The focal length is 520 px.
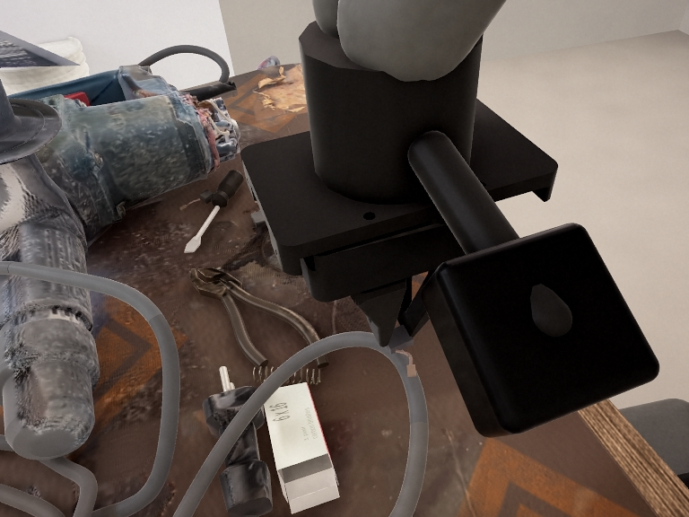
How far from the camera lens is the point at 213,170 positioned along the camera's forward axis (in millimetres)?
504

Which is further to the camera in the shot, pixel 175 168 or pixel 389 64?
pixel 175 168

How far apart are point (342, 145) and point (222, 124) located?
14.17 inches

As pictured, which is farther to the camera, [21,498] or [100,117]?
[100,117]

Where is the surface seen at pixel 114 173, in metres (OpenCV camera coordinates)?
(-0.199, -0.073, 0.452)

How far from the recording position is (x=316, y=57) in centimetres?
15.1

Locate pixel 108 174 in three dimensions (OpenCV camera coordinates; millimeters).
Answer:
(-203, -72, 449)

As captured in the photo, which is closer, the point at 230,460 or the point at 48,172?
the point at 230,460

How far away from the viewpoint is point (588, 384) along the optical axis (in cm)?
11.5

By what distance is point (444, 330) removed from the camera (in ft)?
0.43

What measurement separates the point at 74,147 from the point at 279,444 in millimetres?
296

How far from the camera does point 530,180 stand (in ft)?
0.58

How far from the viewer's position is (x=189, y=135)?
464 mm

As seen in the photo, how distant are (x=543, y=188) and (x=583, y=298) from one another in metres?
0.07

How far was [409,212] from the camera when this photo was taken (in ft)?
0.55

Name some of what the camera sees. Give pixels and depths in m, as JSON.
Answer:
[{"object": "flat screwdriver", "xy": [234, 180], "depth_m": 0.499}, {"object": "grey carbon brush", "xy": [402, 341], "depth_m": 0.253}, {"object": "pliers", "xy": [226, 282], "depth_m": 0.411}, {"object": "grey power cord", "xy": [251, 498], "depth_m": 0.269}]

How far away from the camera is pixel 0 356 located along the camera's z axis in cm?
30.7

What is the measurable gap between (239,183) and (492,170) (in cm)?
35.8
